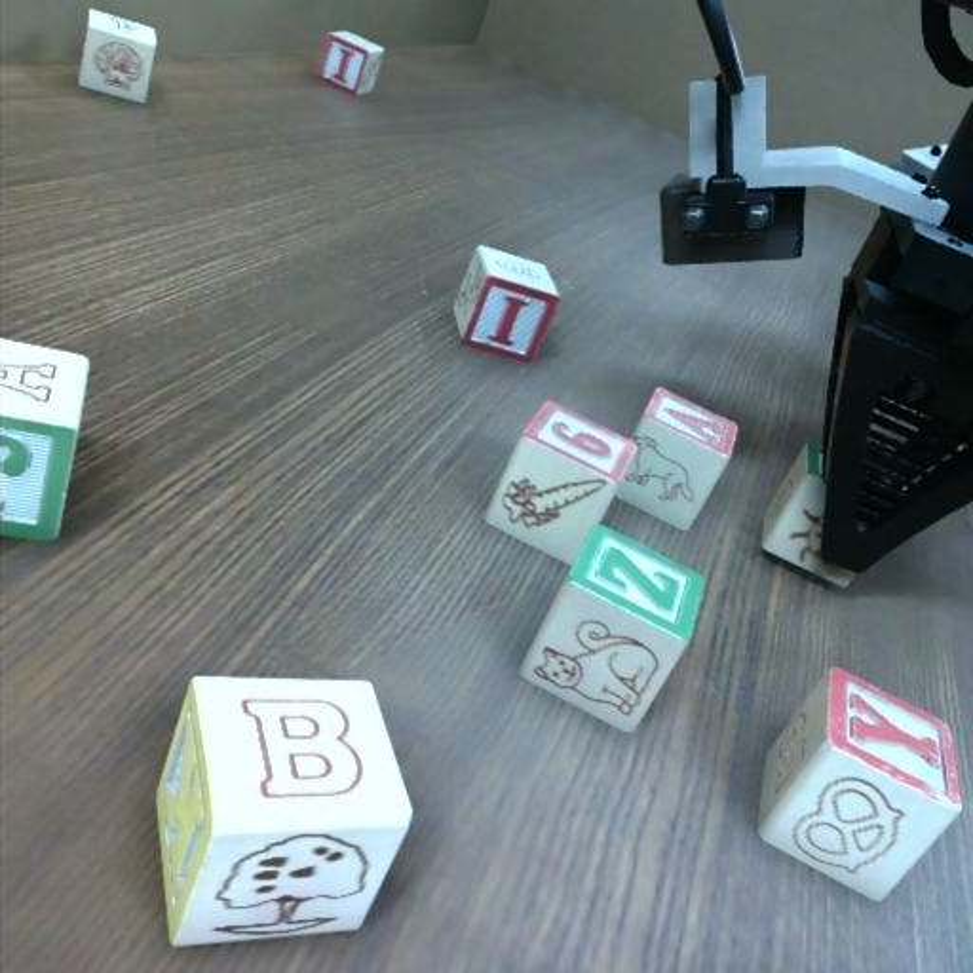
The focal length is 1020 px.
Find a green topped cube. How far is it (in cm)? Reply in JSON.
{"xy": [618, 620], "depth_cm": 22.4}
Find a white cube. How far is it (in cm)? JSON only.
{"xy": [329, 795], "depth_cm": 15.2}
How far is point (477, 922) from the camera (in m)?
0.179
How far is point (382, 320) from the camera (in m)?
0.382
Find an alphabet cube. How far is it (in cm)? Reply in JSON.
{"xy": [835, 780], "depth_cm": 21.1}
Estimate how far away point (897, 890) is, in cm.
22.6
